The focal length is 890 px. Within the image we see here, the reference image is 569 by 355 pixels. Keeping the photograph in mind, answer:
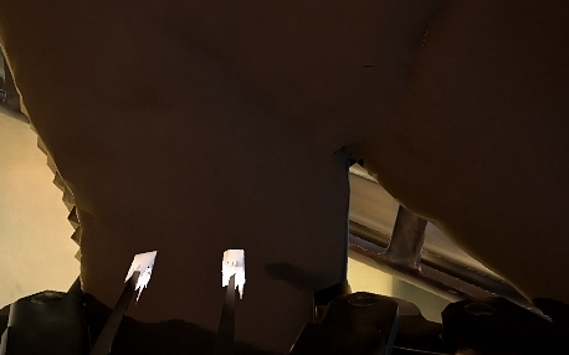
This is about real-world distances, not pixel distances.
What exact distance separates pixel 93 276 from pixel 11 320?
0.018m

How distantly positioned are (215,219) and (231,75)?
0.025m

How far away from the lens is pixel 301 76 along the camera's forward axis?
0.157 meters

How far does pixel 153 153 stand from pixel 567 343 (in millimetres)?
70

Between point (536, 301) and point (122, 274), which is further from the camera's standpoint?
point (536, 301)

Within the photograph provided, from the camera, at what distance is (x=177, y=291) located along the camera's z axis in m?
0.149

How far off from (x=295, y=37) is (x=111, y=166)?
39 mm

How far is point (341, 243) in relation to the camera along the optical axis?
0.163m

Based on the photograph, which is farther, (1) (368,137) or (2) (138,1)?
(1) (368,137)

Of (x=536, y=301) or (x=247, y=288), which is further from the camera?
(x=536, y=301)

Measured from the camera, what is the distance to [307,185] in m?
0.160

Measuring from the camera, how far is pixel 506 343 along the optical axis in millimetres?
130

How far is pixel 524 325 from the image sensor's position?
0.135 metres

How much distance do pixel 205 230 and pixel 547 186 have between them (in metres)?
0.064

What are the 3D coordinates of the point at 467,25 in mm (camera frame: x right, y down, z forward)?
(32, -27, 158)

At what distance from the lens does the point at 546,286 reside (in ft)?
0.561

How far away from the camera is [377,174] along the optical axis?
0.171m

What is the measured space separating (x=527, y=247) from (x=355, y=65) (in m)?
0.047

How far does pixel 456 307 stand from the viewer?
0.467 feet

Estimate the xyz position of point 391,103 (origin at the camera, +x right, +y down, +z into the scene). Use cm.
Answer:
(2.0, -1.4, 16.3)

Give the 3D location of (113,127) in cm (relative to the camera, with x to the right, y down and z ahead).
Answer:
(-2.8, -0.8, 14.6)
